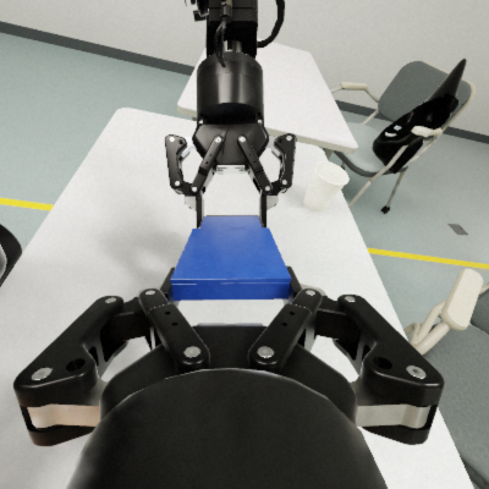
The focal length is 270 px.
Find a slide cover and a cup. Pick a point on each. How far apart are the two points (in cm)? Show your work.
Slide cover: pixel (212, 247), depth ≈ 20.3 cm
Cup: pixel (322, 192), depth ≈ 55.5 cm
Gap across the image ≈ 22.8 cm
Depth gap = 55.5 - 20.3 = 35.2 cm
Distance = √(gap across the image² + depth gap²) = √(22.8² + 35.2²) = 41.9 cm
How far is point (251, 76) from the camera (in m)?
0.270
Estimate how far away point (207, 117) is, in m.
0.288
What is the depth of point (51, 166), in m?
1.613
